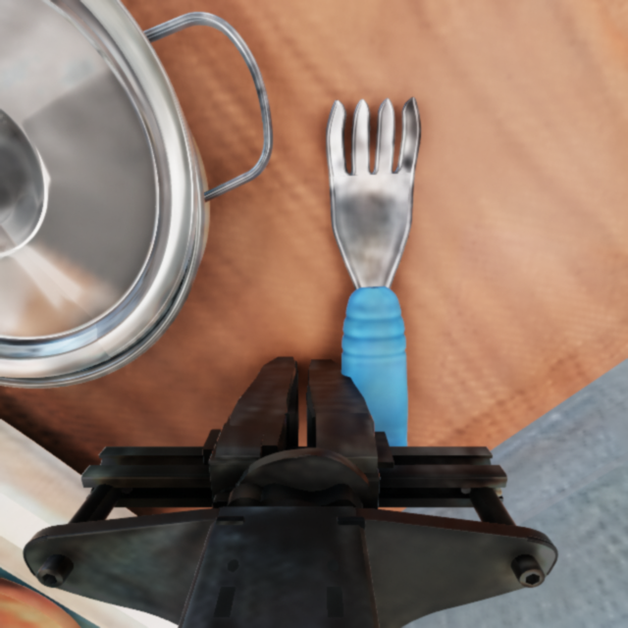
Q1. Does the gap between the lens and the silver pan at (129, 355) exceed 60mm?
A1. Yes.

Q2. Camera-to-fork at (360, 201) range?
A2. About 107mm.

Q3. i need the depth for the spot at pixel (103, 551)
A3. About 66mm.

